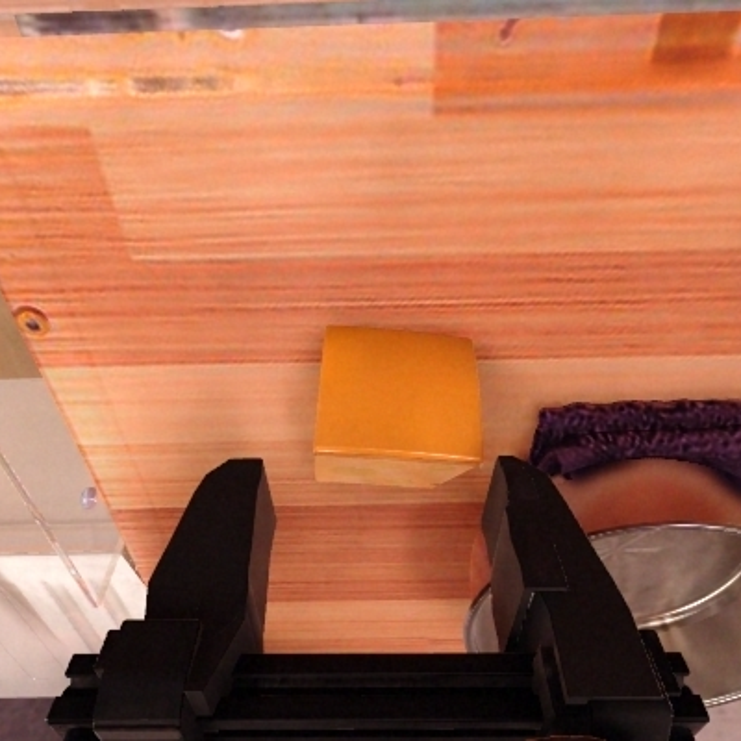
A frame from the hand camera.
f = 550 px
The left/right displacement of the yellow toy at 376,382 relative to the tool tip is 0.1 cm to the left.
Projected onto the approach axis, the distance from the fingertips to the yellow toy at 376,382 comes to 2.0 cm.
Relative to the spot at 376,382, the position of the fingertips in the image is lower.
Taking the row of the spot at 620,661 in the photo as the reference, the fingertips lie above it.
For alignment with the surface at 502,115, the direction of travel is right.
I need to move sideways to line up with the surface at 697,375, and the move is 8.8 cm to the right.
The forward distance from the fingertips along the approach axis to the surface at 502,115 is 4.0 cm.
